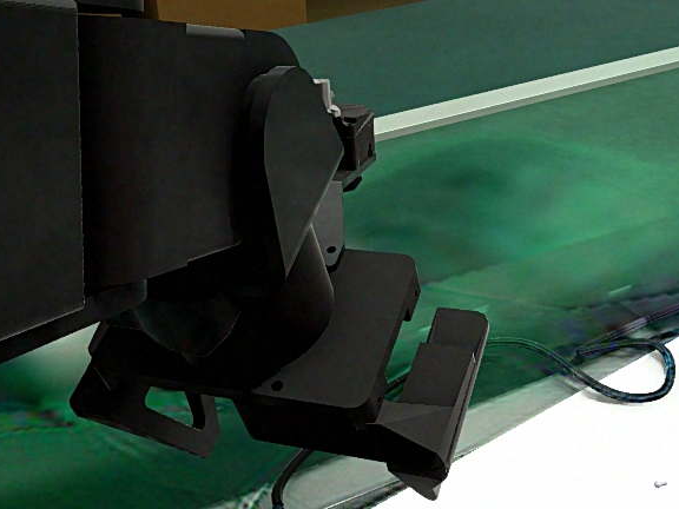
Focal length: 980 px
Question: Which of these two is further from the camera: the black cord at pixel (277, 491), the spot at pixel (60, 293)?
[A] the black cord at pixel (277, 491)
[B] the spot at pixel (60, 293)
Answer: A

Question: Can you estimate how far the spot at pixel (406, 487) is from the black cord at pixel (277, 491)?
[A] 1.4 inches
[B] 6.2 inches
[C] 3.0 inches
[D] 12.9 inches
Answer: C

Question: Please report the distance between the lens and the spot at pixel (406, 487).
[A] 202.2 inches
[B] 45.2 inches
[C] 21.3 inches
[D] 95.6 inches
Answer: C

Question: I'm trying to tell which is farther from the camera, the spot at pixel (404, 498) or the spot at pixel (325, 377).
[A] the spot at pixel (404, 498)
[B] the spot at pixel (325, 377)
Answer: A

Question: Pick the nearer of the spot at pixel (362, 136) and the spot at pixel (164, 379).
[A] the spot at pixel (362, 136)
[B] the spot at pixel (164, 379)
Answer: B

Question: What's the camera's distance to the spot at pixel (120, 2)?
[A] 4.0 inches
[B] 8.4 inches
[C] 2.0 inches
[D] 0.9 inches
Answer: B

